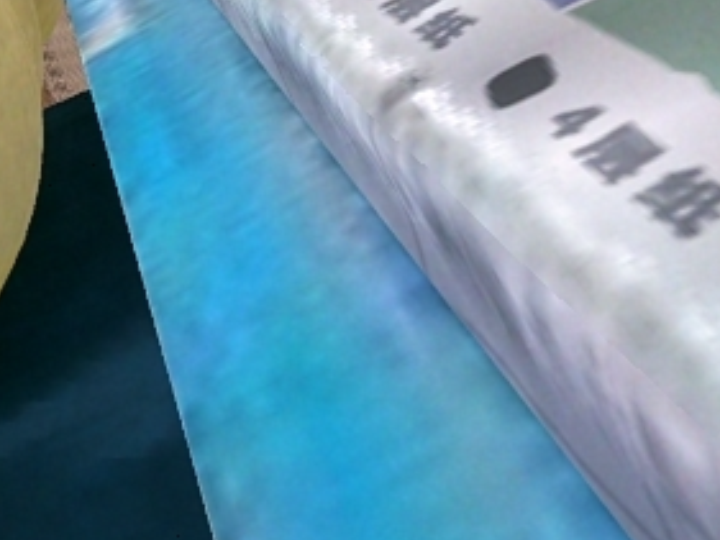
Prompt: So which is further, the spot at pixel x=24, y=262 or the spot at pixel x=213, y=180?
Response: the spot at pixel x=24, y=262

Prompt: In this picture, how far from the camera is the spot at pixel x=467, y=277?
Response: about 5.0 inches

Prompt: Camera-to-spot at pixel x=249, y=144 range?
Response: about 6.1 inches

Prompt: Please tell me whether the spot at pixel x=39, y=513 or the spot at pixel x=493, y=221 is farther from the camera.
Response: the spot at pixel x=39, y=513

